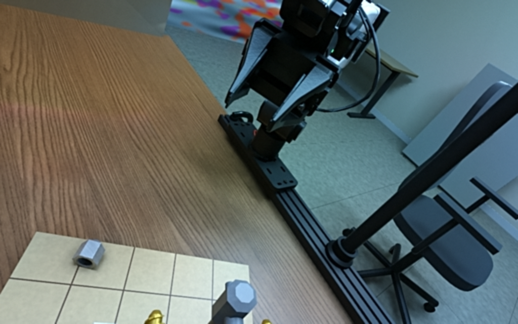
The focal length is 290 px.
1. I'm about to grab the nut located at (x=83, y=257). How wide is it?
Options: 1.4 centimetres | 2.6 centimetres
2.6 centimetres
2. Depth estimate for the nut located at (x=83, y=257), please.
Options: 29.5 centimetres | 20.3 centimetres
29.5 centimetres
